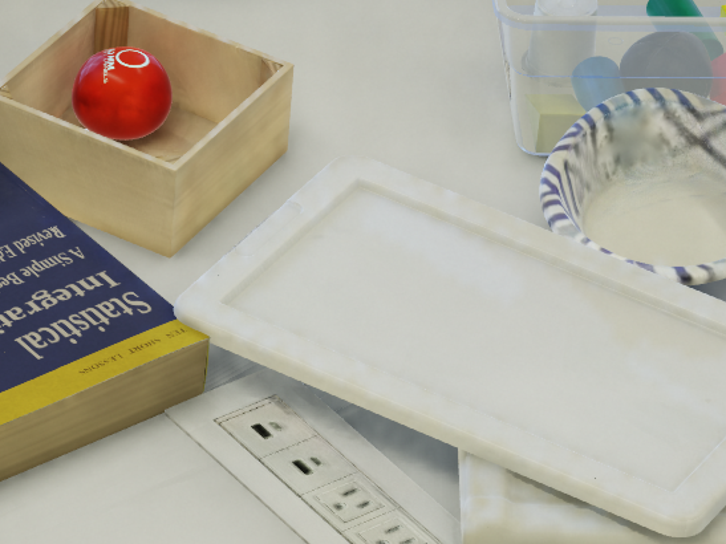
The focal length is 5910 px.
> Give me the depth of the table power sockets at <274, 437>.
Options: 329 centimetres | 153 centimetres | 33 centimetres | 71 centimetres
329 centimetres
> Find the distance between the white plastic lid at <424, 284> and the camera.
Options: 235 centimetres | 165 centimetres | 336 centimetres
336 centimetres
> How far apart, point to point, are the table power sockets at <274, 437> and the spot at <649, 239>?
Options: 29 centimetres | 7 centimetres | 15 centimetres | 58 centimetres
29 centimetres
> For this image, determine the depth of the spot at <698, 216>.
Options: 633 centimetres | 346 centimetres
346 centimetres
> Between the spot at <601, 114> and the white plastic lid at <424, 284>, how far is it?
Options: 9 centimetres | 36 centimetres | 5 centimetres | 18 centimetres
18 centimetres
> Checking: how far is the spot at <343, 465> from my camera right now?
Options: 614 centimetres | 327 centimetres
327 centimetres
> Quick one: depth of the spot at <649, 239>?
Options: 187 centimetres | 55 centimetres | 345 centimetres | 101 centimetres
345 centimetres
